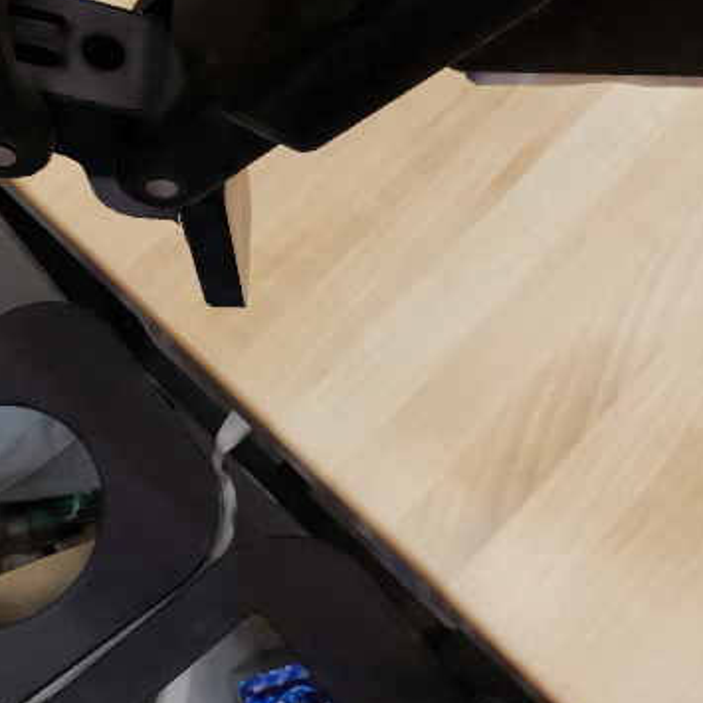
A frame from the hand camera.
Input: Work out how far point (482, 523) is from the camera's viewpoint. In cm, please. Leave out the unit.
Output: 29.7
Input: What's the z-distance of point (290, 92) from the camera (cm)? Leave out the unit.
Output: 8.5
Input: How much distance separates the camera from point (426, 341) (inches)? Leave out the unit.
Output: 12.4
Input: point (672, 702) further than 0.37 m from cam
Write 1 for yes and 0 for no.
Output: 0
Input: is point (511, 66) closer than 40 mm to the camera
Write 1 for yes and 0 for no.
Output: 0
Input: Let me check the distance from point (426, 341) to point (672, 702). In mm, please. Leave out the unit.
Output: 142
